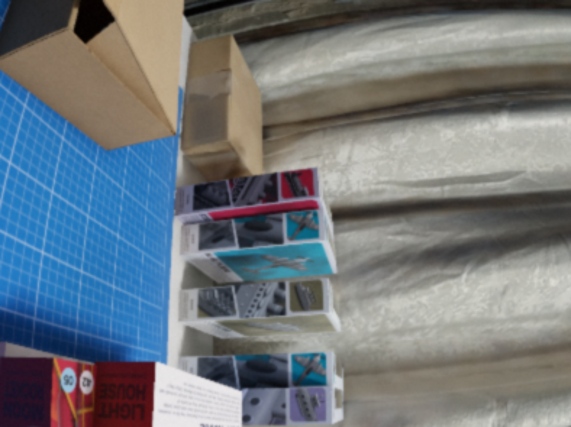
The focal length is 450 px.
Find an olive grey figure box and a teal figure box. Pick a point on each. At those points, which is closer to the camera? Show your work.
Olive grey figure box: at (305, 296), depth ≈ 50.2 cm
Teal figure box: at (225, 262), depth ≈ 59.0 cm
Comparison: 50.2 < 59.0
Closer: olive grey figure box
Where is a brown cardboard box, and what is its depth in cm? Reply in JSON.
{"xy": [102, 38], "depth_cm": 25.4}
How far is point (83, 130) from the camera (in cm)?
36.3
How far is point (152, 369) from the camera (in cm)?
23.1
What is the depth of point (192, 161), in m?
0.613
